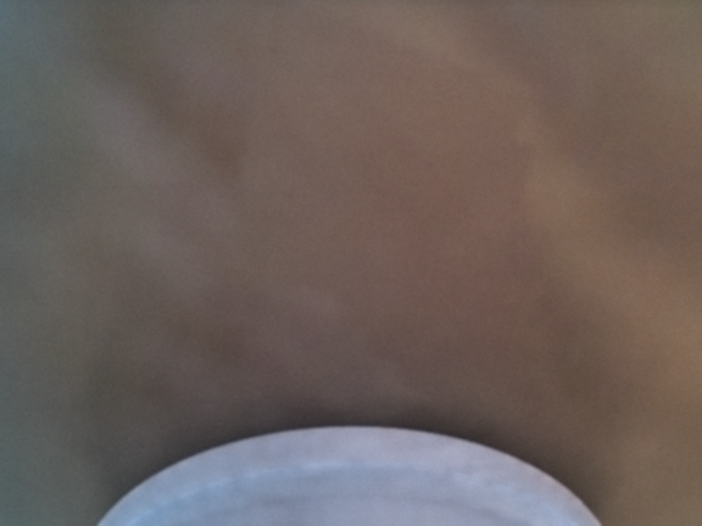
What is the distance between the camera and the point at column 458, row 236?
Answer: 8.0 centimeters
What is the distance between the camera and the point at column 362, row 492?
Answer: 7.6 centimeters
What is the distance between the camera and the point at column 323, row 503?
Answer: 7.6 centimeters
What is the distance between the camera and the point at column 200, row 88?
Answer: 7.2 centimeters
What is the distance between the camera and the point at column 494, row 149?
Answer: 7.5 centimeters
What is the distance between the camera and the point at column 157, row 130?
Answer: 7.4 centimeters
